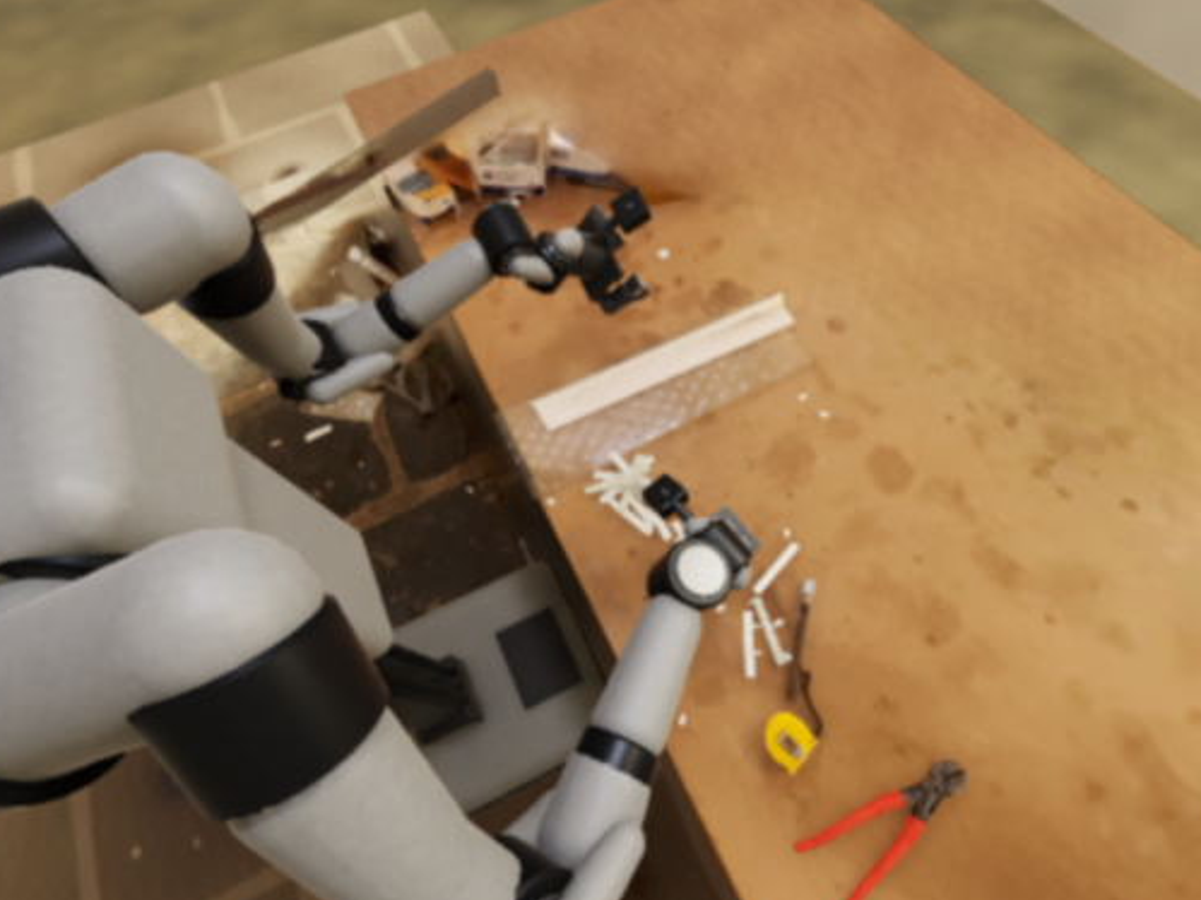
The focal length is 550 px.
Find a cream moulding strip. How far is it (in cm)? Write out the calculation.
Position in the image: (559, 415)
Edge pixels: (539, 417), (786, 309)
Span in pixels = √((786 - 539)² + (417 - 309)²) = 270 px
Physical span ≈ 45.6 cm
Depth = focal length · physical span / span in pixels = 550 · 45.6 / 270 = 92.9 cm
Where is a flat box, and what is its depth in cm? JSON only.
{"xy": [566, 169], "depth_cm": 108.6}
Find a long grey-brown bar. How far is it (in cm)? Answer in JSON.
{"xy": [456, 109], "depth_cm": 117.9}
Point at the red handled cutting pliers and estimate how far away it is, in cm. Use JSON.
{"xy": [951, 780], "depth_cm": 64.3}
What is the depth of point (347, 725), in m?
0.25
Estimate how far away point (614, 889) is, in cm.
34.9
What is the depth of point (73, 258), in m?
0.36
